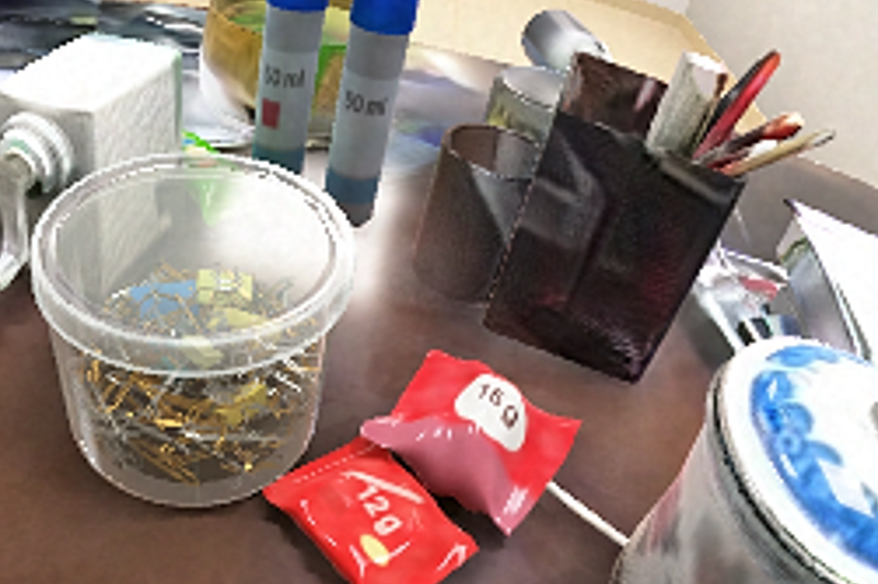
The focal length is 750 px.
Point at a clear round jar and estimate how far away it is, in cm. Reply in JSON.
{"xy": [264, 424], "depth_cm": 22.0}
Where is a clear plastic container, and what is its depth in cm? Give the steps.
Pixel: (218, 232)
Endpoints: (32, 264), (355, 264)
Size in the image = 355 - 32 = 323 px
Physical size ≈ 9.3 cm
Distance from the camera = focal length * physical size / size in the image = 750 * 9.3 / 323 = 21.6 cm
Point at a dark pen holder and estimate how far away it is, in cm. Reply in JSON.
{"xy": [603, 215], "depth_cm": 27.1}
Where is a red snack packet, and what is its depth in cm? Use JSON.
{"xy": [365, 498], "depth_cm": 23.6}
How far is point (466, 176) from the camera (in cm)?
29.5
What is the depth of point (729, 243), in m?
0.43
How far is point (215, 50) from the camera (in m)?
0.39
